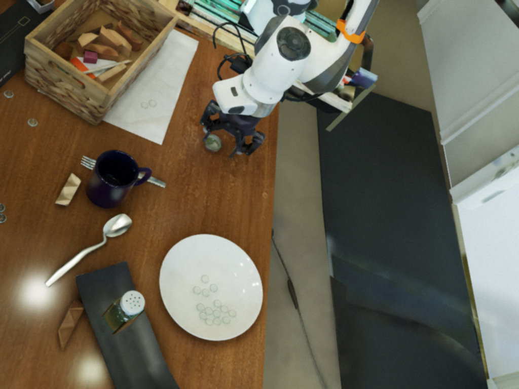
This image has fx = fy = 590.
Operator: What's the actual width of the white plate near (192, 257)?
Robot: ~219 millimetres
Operator: Jaw opening for the dark blue cup near (116, 181)?
Robot: ~82 millimetres
Operator: longest dimension the dark blue cup near (116, 181)
Robot: ~118 millimetres
